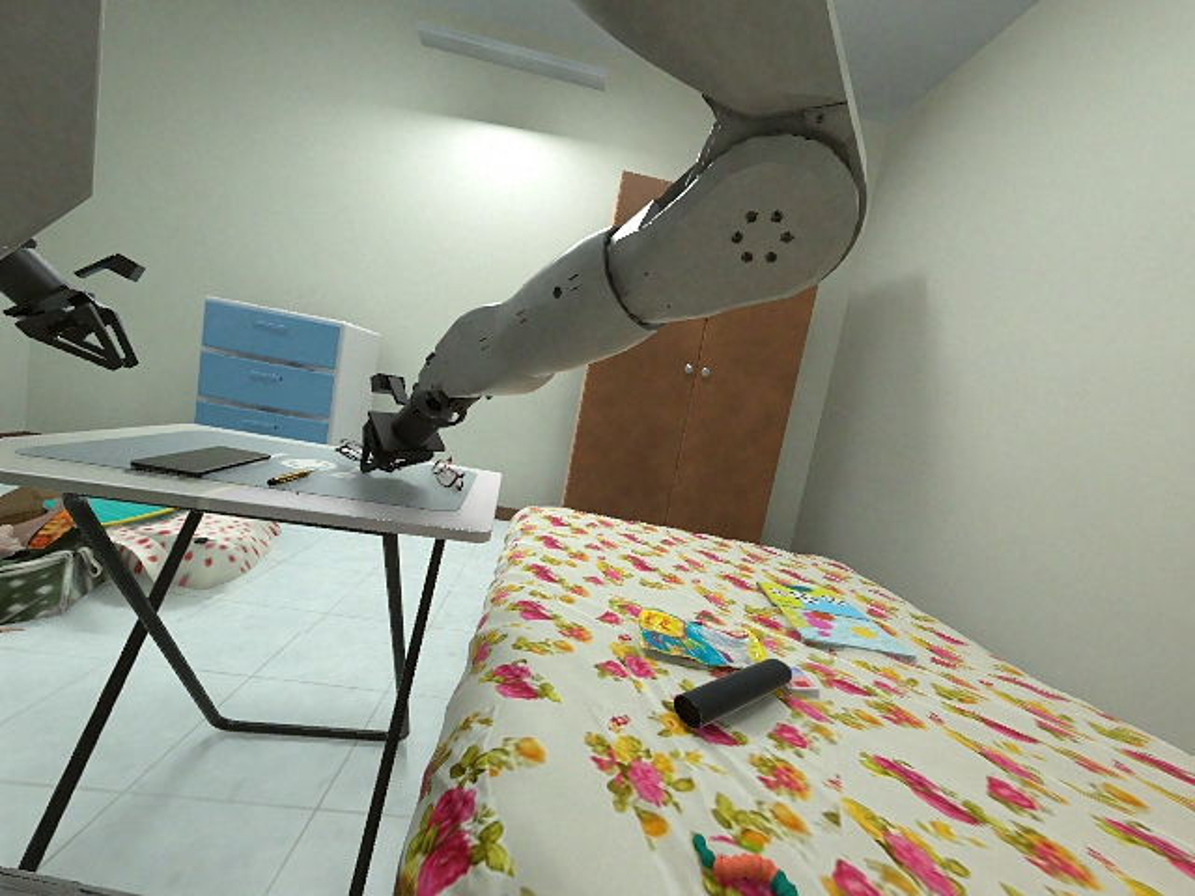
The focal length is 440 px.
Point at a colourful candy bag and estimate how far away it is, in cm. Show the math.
Location: (661, 637)
Endpoints: (638, 627), (765, 653)
Size in the image = sqrt((765 - 638)^2 + (653 - 627)^2) = 130 px
Real size ≈ 21.3 cm
Depth = focal length * real size / size in the image = 440 * 21.3 / 130 = 72.1 cm
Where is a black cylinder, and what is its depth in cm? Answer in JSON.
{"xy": [695, 706], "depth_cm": 52.1}
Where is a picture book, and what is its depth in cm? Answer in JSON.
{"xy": [865, 639], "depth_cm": 90.8}
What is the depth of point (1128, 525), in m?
1.184
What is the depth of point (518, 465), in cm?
254.9
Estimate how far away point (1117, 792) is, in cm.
55.4
